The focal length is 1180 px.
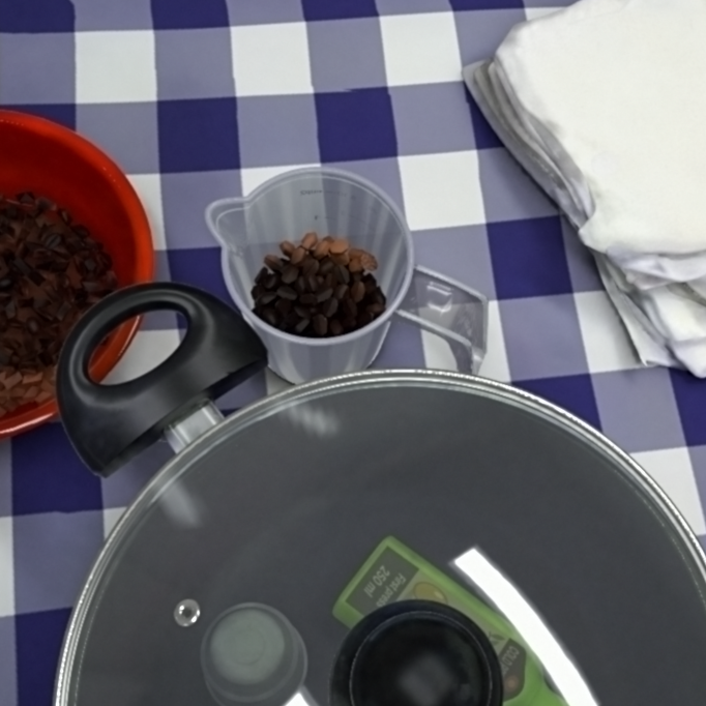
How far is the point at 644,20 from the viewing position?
0.612 meters

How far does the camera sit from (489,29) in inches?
25.80

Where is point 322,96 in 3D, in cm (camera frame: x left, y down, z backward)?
(1.6, -13.8, -63.7)

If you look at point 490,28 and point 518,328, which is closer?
point 518,328

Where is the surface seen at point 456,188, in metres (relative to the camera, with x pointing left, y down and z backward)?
(-0.055, -0.087, -0.620)

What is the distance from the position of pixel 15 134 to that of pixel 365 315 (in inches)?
7.30

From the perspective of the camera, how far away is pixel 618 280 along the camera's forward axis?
0.588 m

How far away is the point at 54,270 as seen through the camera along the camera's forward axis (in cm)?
58.2

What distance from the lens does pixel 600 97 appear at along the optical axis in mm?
596

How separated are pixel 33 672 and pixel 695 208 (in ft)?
1.221

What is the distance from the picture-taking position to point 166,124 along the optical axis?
628 mm

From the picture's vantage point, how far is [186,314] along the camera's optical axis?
47.3 centimetres

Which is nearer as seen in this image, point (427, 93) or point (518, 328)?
point (518, 328)

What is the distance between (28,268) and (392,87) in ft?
0.702

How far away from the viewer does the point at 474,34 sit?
0.654 meters

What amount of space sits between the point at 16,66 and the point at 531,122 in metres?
0.274
